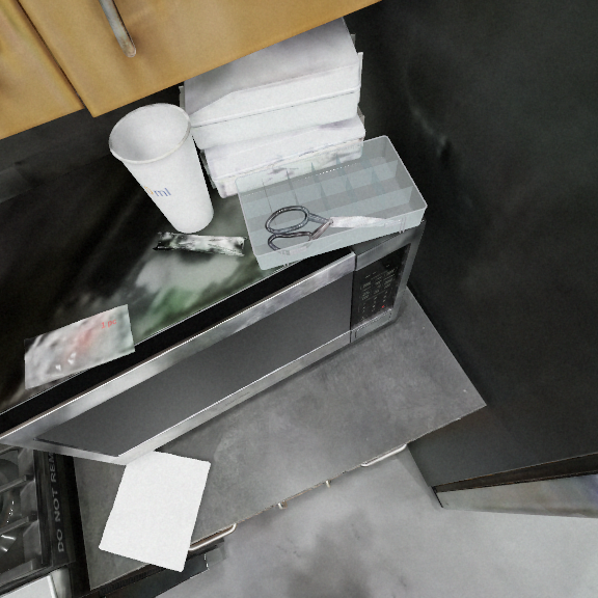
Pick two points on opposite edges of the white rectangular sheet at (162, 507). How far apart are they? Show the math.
Real size ≈ 14.5 cm
Opposite edges: (116, 495), (196, 517)
Size in pixels = √((196 − 116)² + (517 − 495)²) = 83 px
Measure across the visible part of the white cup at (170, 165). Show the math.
Real size ≈ 7.2 cm
Opposite edges: (144, 188), (195, 146)
Size in pixels = √((195 − 144)² + (188 − 146)²) = 66 px
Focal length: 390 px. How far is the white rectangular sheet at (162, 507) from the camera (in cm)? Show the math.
Distance from the camera = focal length × real size ÷ size in pixels = 390 × 14.5 ÷ 83 = 68.1 cm
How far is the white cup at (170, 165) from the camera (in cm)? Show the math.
Distance from the camera = focal length × real size ÷ size in pixels = 390 × 7.2 ÷ 66 = 42.5 cm
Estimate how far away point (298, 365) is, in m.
0.678
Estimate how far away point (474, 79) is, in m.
0.403
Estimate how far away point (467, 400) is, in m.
0.663
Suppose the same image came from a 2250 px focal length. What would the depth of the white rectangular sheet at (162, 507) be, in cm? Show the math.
Distance from the camera = focal length × real size ÷ size in pixels = 2250 × 14.5 ÷ 83 = 393.1 cm
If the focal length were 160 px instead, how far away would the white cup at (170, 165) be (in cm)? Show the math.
Distance from the camera = focal length × real size ÷ size in pixels = 160 × 7.2 ÷ 66 = 17.5 cm
